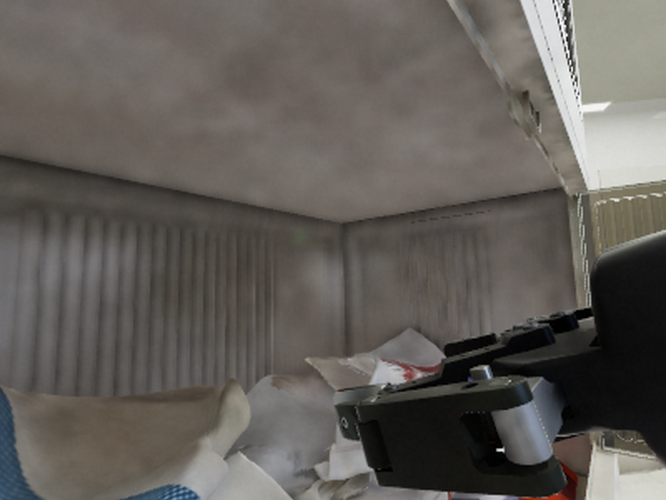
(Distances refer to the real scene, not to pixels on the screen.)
* **Euclidean the spot at pixel 297,214–the spot at pixel 375,232:** 10.6 centimeters
* **farther from camera (the spot at pixel 457,44 vs the spot at pixel 267,445):** the spot at pixel 267,445
* **depth of the spot at pixel 353,489:** 21.8 centimeters
* **the spot at pixel 375,232 observed depth:** 45.2 centimeters
* **z offset the spot at pixel 343,449 from the spot at pixel 398,35:** 8.9 centimeters
* **line length the spot at pixel 353,489 to the spot at pixel 457,44:** 24.5 centimeters
* **3D distance between the spot at pixel 267,445 and the spot at pixel 398,35:** 23.7 centimeters
* **the spot at pixel 297,214 depth from viewpoint:** 42.1 centimeters
